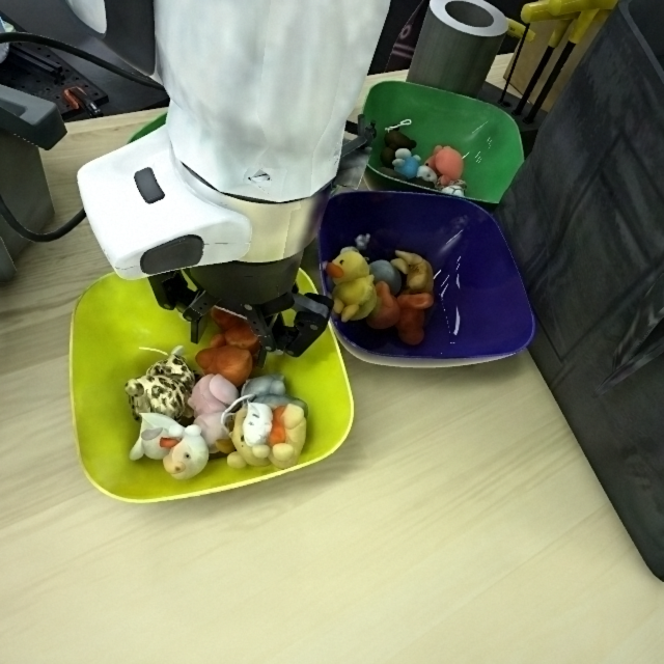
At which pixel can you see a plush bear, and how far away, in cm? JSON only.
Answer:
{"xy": [411, 170], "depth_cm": 61.4}

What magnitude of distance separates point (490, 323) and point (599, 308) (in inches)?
5.53

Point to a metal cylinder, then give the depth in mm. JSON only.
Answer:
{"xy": [455, 56], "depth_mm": 598}

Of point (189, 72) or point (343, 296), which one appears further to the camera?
point (343, 296)

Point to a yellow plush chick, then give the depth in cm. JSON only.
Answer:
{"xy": [349, 263], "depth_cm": 47.2}

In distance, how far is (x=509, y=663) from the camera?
0.374m

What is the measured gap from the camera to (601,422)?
434 mm

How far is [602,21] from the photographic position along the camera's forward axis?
2.011ft

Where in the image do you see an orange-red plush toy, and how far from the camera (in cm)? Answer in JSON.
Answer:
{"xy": [406, 322], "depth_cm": 49.7}

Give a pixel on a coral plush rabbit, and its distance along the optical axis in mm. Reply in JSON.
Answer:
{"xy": [446, 167], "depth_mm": 604}

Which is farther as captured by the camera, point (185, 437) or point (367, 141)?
point (185, 437)

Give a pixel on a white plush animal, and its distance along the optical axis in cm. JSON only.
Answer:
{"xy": [182, 454], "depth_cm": 36.3}

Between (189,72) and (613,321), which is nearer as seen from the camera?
(189,72)

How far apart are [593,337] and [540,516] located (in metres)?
0.171

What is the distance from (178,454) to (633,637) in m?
0.388

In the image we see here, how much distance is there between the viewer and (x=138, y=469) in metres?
0.376

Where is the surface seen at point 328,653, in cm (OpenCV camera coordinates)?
(-0.3, 23.2, 35.8)

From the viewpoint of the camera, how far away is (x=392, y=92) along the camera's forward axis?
24.98 inches

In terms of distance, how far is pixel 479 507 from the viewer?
0.435 metres

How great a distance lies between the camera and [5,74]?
2.579 ft

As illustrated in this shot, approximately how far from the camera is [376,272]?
510 mm

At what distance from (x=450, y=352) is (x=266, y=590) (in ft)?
0.914

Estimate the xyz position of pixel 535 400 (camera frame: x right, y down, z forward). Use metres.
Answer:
(0.207, 0.070, 0.505)
